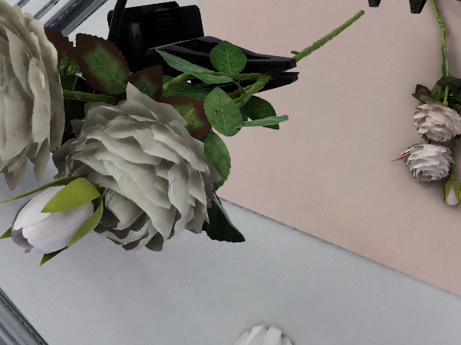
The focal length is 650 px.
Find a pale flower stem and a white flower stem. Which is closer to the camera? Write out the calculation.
Pale flower stem: at (423, 162), depth ≈ 82.1 cm
White flower stem: at (148, 129), depth ≈ 24.5 cm
Depths: 24.5 < 82.1
Closer: white flower stem
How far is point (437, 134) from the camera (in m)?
0.817
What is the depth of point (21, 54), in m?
0.223
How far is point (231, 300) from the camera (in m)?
0.850
